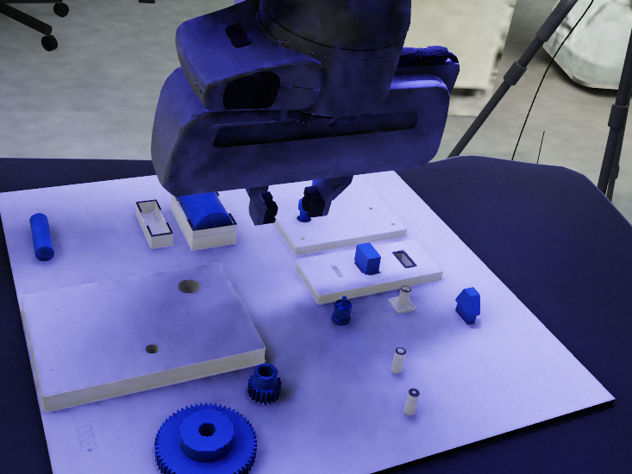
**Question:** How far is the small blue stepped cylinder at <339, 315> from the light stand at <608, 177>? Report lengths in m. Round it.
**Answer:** Approximately 1.15 meters.

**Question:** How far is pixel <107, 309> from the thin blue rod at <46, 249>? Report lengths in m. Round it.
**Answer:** Approximately 0.09 meters.

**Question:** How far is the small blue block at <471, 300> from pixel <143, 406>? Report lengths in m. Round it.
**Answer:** Approximately 0.26 meters.

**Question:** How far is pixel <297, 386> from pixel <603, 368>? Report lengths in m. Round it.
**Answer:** Approximately 0.24 meters.

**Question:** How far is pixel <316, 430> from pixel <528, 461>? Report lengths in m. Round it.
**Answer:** Approximately 0.14 meters.

